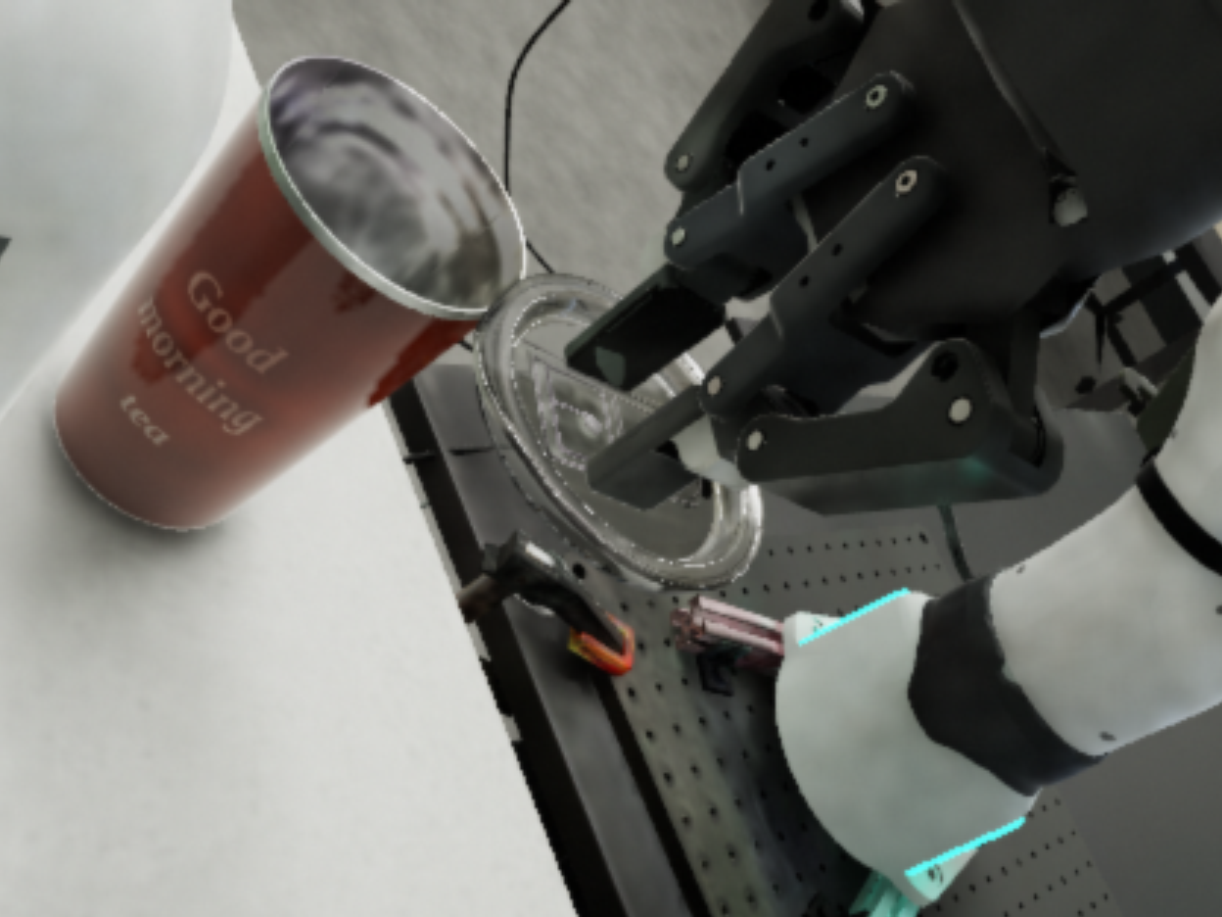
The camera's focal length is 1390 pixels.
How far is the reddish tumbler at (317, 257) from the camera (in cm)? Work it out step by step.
Real size ~ 16.0 cm
Edge pixels: (88, 487), (452, 123)
Size in the image = sqrt((452 - 88)**2 + (487 - 123)**2) = 515 px
Depth = focal length * real size / size in the image = 1390 * 16.0 / 515 = 43.2 cm
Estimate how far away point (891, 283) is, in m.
0.27
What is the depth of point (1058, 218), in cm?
24.6
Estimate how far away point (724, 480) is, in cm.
30.3
